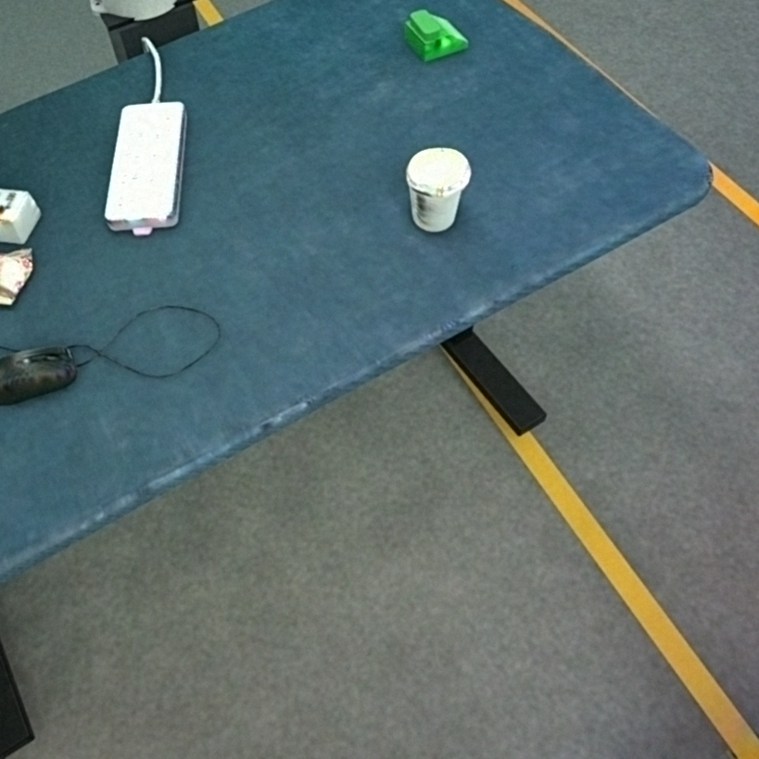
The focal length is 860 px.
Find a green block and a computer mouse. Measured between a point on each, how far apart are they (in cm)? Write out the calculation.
Green block: pixel (424, 37), depth ~ 132.7 cm
Computer mouse: pixel (23, 369), depth ~ 102.3 cm
Difference in the image plane ~ 71.0 cm
Depth difference = 132.7 - 102.3 = 30.4 cm
Total distance = sqrt(difference in the image plane**2 + depth difference**2) = sqrt(71.0**2 + 30.4**2) = 77.2 cm
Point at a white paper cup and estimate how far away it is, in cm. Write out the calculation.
Position in the image: (437, 220)
Opposite edges: (412, 208), (455, 212)
Size in pixels = sqrt((455 - 412)**2 + (212 - 208)**2) = 43 px
Real size ~ 5.7 cm
Depth = focal length * real size / size in pixels = 860 * 5.7 / 43 = 114.0 cm
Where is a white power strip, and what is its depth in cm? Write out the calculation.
Position in the image: (157, 186)
Opposite edges: (114, 162), (181, 172)
Size in pixels = sqrt((181 - 114)**2 + (172 - 162)**2) = 68 px
Real size ~ 10.3 cm
Depth = focal length * real size / size in pixels = 860 * 10.3 / 68 = 130.3 cm
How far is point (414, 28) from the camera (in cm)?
134.9
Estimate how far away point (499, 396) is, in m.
1.741
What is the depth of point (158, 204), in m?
1.183
